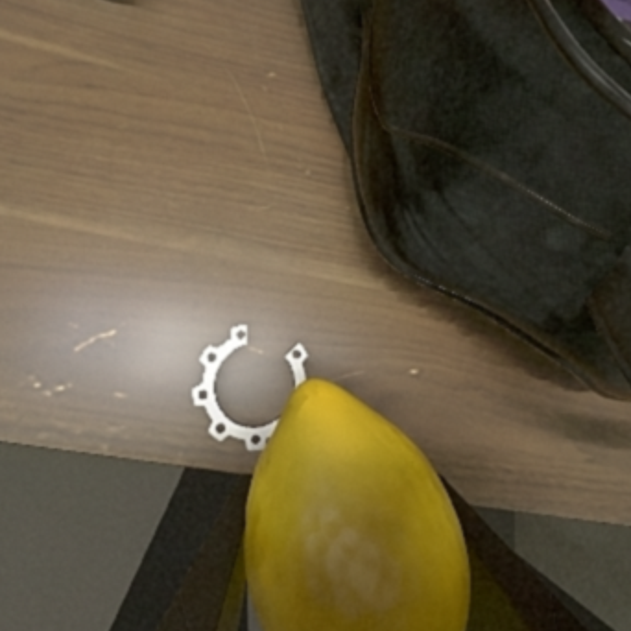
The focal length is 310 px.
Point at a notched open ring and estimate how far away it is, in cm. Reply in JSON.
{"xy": [250, 432], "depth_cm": 15.8}
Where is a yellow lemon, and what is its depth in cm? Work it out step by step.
Position in the image: (364, 504)
Edge pixels: (243, 547), (466, 547)
Apparent span = 466 - 243 = 223 px
Actual span ≈ 5.4 cm
Distance = focal length × actual span / apparent span = 310 × 5.4 / 223 = 7.5 cm
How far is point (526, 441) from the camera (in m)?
0.18
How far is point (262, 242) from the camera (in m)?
0.18
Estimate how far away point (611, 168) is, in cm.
9.3
